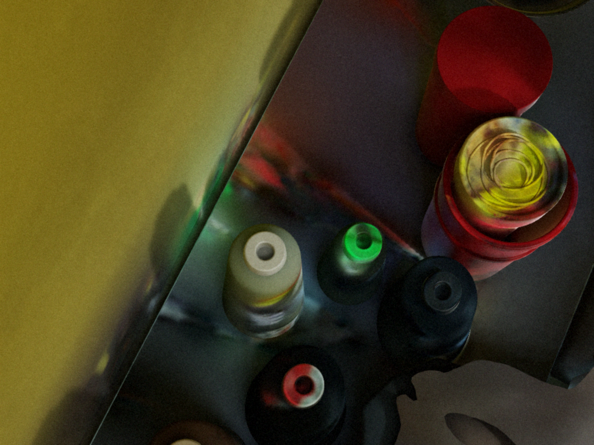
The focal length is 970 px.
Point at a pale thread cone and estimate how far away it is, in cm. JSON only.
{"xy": [259, 287], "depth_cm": 49.5}
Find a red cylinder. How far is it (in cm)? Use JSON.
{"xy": [484, 41], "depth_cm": 54.2}
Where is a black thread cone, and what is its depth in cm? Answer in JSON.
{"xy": [275, 409], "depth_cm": 50.8}
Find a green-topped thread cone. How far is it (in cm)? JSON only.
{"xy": [357, 275], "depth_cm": 54.8}
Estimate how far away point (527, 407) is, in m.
0.519
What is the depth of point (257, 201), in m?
0.636
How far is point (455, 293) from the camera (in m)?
0.531
